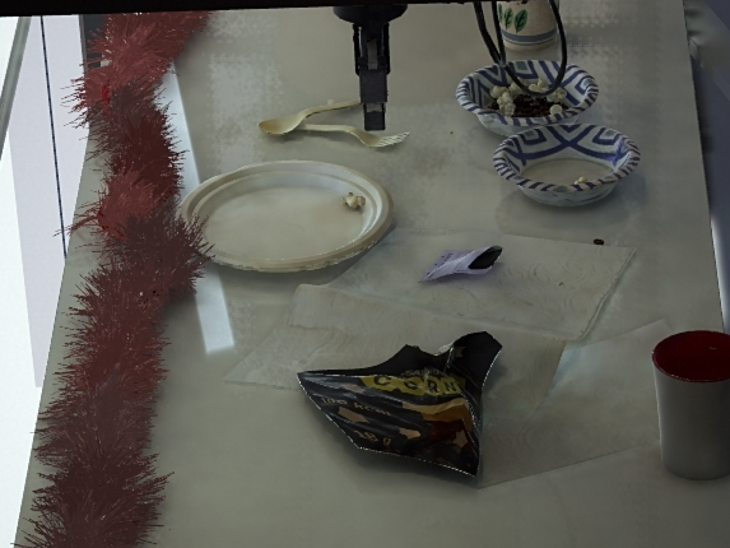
The estimated distance from the bowl @ <562, 154> to the red tinsel garland @ <107, 474> is 0.75 m.
Judging by eye, the cream plastic fork @ <373, 139> is 3.92 m from the camera.
From the viewpoint of this photo, the black snack bag @ <423, 416> is 3.37 m away.
Of the point at <528, 9> and the red tinsel garland @ <107, 474>, nearest the camera position is the red tinsel garland @ <107, 474>.
The point at <703, 352> has a depth from the camera of 3.35 m.
The bowl @ <562, 154> has a depth from the camera of 3.86 m.
From the viewpoint of this photo, the cream plastic spoon @ <279, 122> is 3.95 m away.
